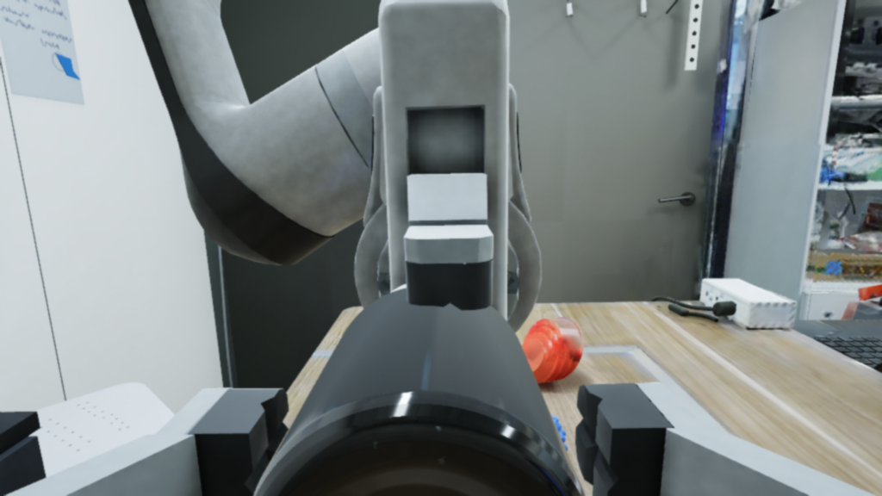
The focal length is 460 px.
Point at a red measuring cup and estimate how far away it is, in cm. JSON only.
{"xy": [550, 344], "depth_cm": 54.6}
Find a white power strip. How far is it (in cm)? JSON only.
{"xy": [776, 311], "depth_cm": 70.7}
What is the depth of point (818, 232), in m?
1.56
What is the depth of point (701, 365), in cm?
60.1
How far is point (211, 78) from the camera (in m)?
0.28
